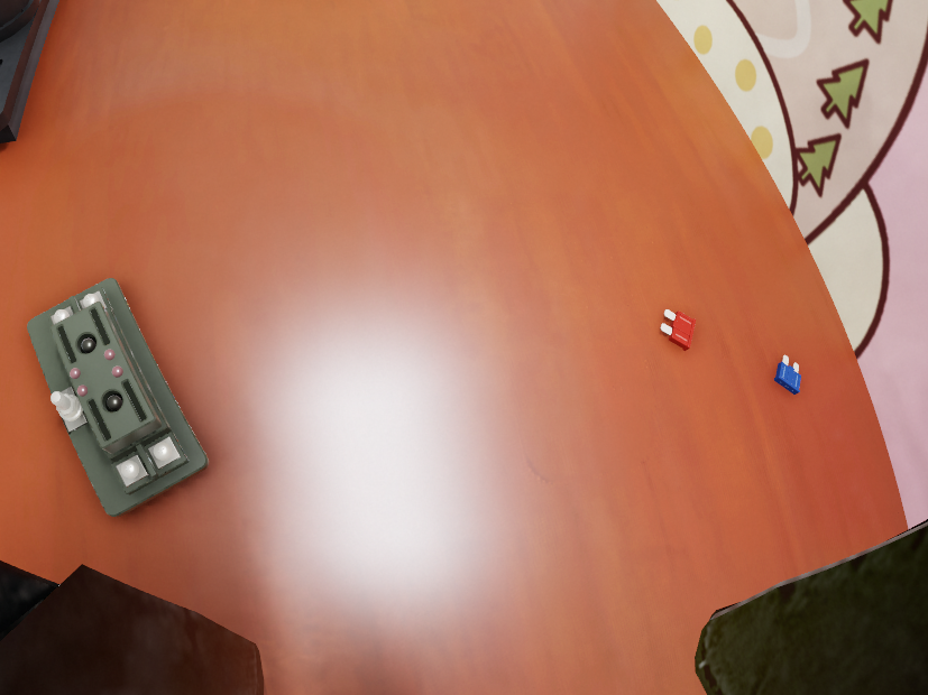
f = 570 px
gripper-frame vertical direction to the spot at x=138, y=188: up
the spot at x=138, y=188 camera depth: 270 mm
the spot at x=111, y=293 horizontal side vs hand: left
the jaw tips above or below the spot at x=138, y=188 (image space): below
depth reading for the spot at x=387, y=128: 317 mm
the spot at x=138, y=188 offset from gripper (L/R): 148 mm left
